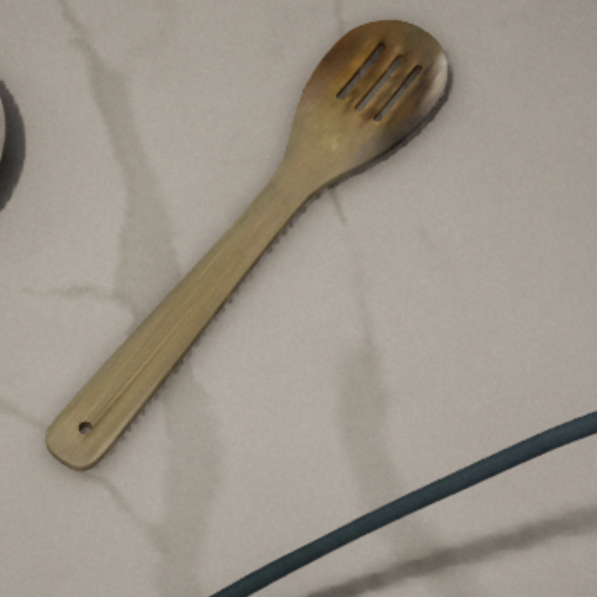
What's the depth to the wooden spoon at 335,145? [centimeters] 85.3 cm
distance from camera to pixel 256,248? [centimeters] 82.5 cm
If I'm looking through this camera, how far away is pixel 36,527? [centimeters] 76.3 cm
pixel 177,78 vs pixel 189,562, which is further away pixel 177,78
